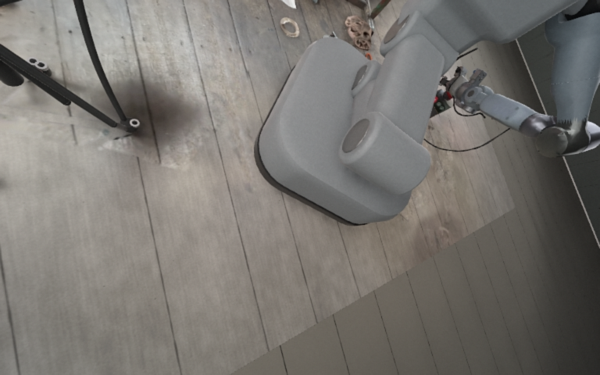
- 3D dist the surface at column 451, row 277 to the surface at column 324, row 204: 95 cm
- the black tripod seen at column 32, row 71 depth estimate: 40 cm
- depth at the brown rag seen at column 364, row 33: 127 cm
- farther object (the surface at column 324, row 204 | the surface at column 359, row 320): the surface at column 359, row 320
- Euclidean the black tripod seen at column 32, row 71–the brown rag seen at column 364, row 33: 137 cm
